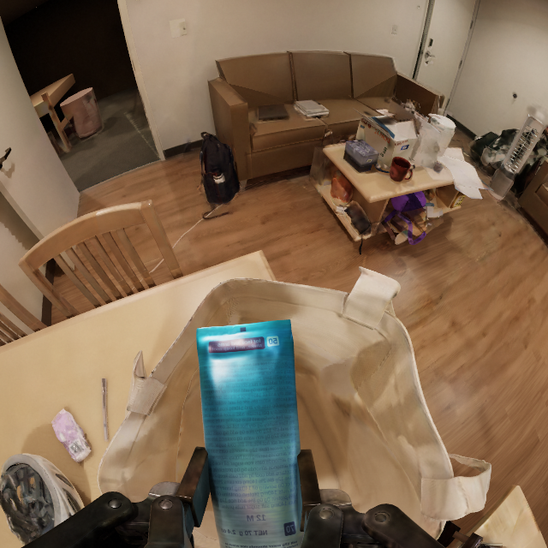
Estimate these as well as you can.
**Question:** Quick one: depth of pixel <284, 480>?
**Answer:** 3.7 in

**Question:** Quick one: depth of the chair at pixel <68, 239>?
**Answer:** 23.7 in

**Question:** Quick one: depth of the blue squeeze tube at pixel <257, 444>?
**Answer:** 4.1 in

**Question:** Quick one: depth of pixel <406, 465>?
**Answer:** 6.5 in

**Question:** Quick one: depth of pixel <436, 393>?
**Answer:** 44.6 in

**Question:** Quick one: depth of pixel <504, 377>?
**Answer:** 44.3 in

